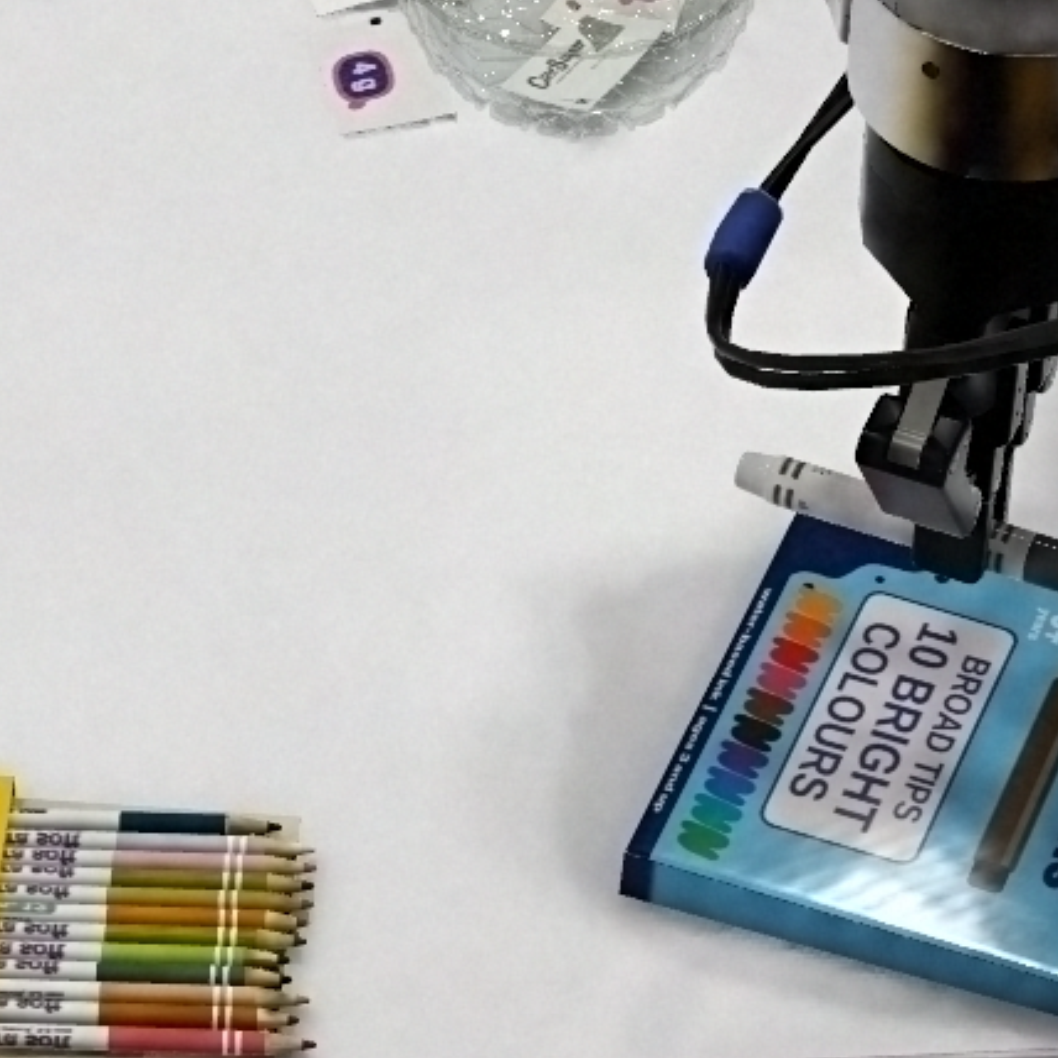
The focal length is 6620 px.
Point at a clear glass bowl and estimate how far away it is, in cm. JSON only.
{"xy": [493, 75], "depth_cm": 218.9}
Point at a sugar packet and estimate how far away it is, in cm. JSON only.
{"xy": [372, 87], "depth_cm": 224.3}
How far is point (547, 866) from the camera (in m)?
1.99
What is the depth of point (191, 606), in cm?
207.2
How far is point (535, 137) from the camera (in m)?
2.23
